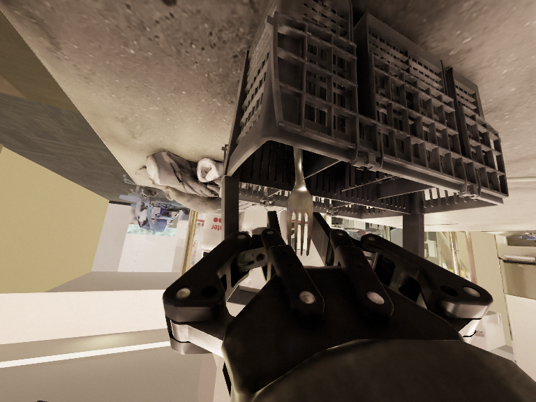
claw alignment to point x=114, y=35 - left by 0.15 metres, up by 0.15 metres
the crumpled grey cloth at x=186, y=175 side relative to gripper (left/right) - left
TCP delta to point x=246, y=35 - left by 0.04 metres, up by 0.15 metres, forward by 0.04 metres
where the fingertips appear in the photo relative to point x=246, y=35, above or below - below
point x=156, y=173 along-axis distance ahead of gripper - 0.25 metres
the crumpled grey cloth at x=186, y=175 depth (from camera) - 0.42 metres
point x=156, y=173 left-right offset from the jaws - left by 0.24 metres
